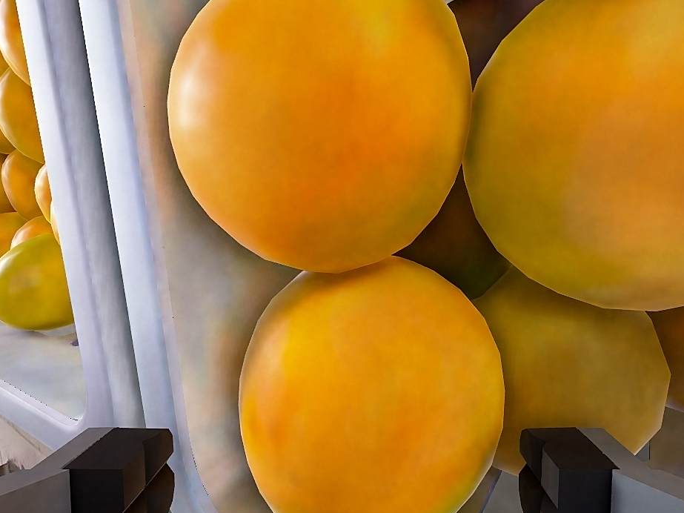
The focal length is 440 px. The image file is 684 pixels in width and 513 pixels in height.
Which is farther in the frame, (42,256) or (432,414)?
(42,256)

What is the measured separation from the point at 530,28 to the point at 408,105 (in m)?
0.02

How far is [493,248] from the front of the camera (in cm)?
10.1

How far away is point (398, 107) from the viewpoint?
6.4 centimetres

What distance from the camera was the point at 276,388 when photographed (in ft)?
0.29

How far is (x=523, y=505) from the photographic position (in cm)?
8.2

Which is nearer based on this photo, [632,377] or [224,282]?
[632,377]

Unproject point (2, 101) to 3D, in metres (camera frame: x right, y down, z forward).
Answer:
(-0.183, -0.084, 0.247)

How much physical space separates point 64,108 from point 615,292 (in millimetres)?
124

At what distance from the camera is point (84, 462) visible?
0.07 metres

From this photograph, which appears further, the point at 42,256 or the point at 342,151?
the point at 42,256

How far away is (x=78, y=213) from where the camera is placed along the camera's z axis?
0.367 feet

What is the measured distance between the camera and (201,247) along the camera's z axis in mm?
106

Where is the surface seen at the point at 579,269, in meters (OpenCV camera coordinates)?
(0.040, 0.002, 0.070)

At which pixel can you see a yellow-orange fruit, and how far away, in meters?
(324,170), 0.067 meters

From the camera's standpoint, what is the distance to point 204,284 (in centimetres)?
10.8

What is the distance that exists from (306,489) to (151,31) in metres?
0.10

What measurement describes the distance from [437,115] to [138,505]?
0.08 m
